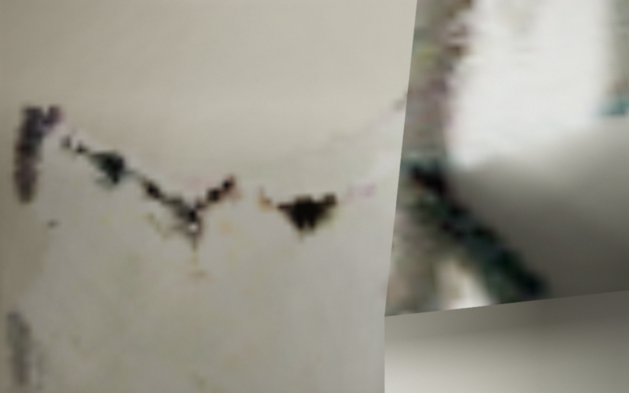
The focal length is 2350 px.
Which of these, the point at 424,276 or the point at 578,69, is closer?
the point at 424,276

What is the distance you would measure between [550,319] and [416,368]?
0.108 ft

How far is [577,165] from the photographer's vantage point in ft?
1.79

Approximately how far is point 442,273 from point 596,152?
0.05 metres

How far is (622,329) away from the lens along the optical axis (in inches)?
20.98

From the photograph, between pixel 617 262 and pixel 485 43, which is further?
pixel 485 43

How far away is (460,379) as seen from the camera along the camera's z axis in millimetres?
540

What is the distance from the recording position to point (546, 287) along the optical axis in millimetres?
523

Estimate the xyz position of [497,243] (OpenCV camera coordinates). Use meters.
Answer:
(0.041, 0.011, 0.531)

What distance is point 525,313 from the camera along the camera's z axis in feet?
1.72

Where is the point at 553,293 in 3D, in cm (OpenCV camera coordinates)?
(5.3, 2.2, 52.2)

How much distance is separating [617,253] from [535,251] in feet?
0.06

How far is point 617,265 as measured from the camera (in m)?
0.53

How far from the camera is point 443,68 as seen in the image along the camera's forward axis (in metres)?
0.57

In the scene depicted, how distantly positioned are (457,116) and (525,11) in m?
0.04

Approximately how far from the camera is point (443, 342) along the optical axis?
52.9cm

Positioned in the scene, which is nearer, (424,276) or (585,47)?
(424,276)

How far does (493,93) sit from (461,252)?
0.05 metres

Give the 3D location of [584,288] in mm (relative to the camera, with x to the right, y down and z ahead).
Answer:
(60, 20, 522)

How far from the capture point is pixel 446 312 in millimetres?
520

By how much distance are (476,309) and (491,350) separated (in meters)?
0.02
